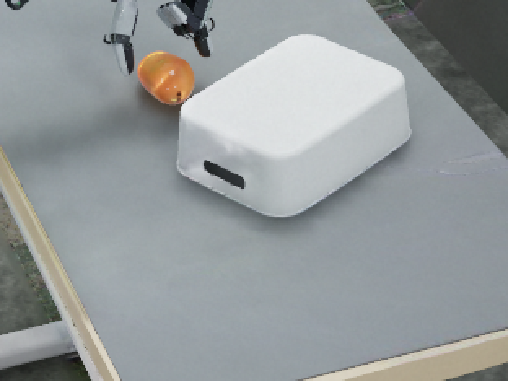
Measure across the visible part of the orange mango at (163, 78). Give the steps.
Physical span ~ 6.6 cm
Opposite edges: (150, 92), (183, 59)
Span in pixels = sqrt((183 - 150)**2 + (92 - 59)**2) = 47 px
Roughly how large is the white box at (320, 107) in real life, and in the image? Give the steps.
Physical span ~ 29.4 cm
Opposite edges: (200, 183), (390, 65)
Span in pixels = sqrt((390 - 200)**2 + (183 - 65)**2) = 224 px
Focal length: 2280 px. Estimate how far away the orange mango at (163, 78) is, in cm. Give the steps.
Depth = focal length * physical span / span in pixels = 2280 * 6.6 / 47 = 320.2 cm
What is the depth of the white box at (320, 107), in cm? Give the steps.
Depth = focal length * physical span / span in pixels = 2280 * 29.4 / 224 = 299.2 cm
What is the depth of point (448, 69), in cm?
451.3
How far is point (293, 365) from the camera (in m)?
2.592
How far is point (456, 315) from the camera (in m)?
2.644
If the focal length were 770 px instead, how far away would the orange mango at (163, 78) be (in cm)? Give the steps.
Depth = focal length * physical span / span in pixels = 770 * 6.6 / 47 = 108.1 cm
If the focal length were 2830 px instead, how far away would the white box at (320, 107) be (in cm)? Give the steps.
Depth = focal length * physical span / span in pixels = 2830 * 29.4 / 224 = 371.4 cm
